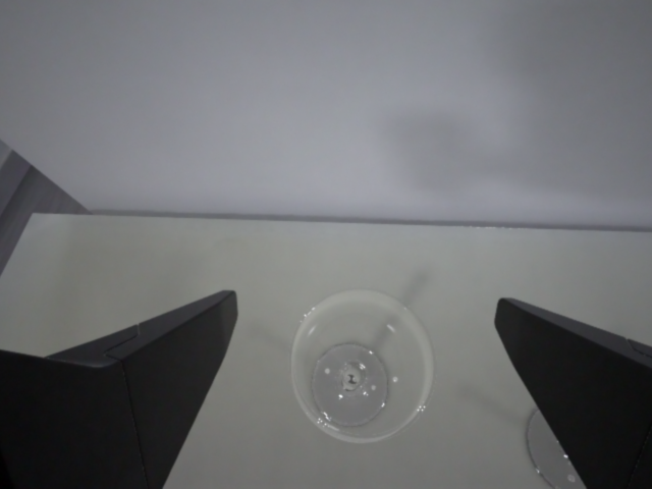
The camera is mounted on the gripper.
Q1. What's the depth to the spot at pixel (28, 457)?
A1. 4.4 cm

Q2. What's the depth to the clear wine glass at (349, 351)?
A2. 17.8 cm

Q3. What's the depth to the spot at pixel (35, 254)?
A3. 29.3 cm

